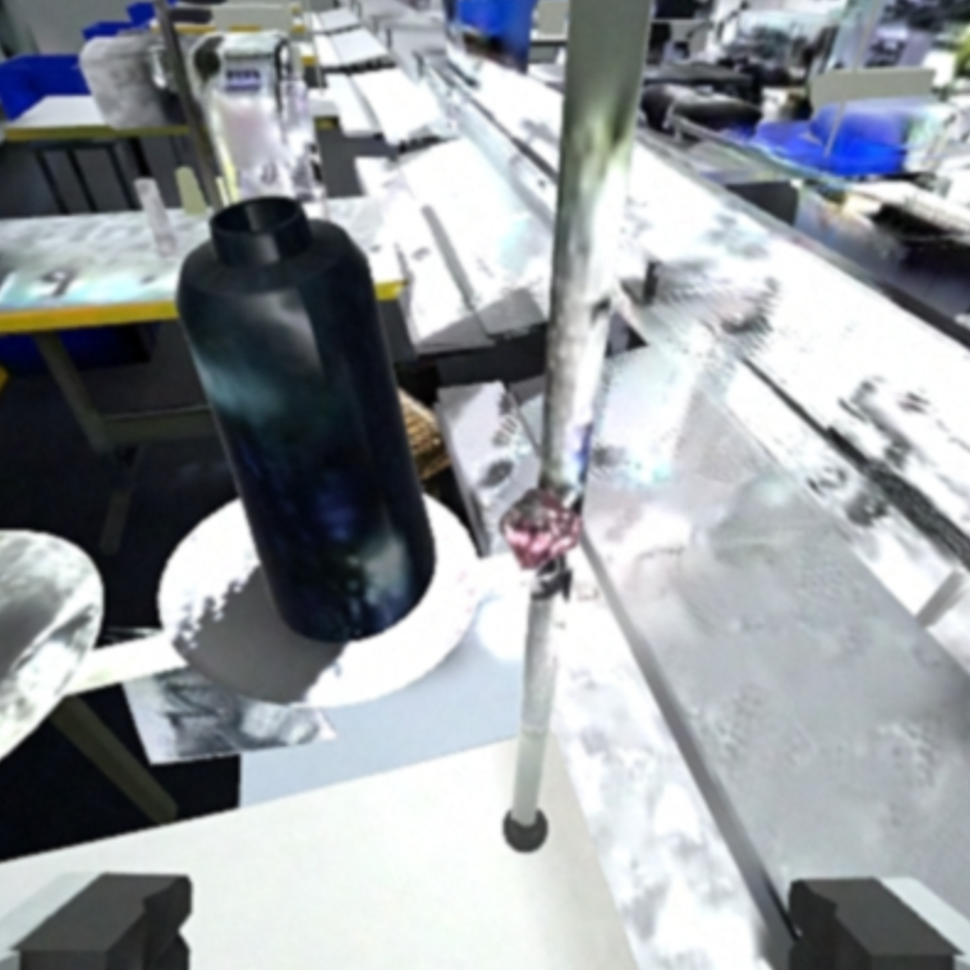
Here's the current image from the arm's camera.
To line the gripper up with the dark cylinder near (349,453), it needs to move 1.6 in left.
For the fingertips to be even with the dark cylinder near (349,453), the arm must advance 3.6 in.
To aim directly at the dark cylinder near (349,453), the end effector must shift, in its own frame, up.
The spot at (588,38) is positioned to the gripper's right.
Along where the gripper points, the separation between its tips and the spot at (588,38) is 2.5 in.
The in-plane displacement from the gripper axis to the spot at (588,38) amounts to 0.9 in right and 7.0 in up.
